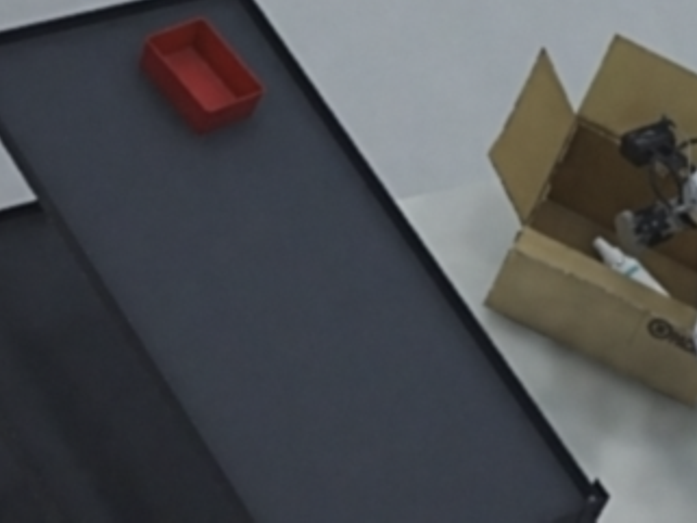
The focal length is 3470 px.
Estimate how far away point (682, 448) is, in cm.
446.9
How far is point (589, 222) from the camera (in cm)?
469.2
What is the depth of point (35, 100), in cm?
388.7
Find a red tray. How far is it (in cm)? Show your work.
Location: (203, 100)
Opposite edges: (162, 30), (238, 121)
Apparent size = sqrt((238 - 162)^2 + (121 - 30)^2) = 119 px
True size: about 13.7 cm
Distance = focal length * true size / apparent size = 3470 * 13.7 / 119 = 399.5 cm
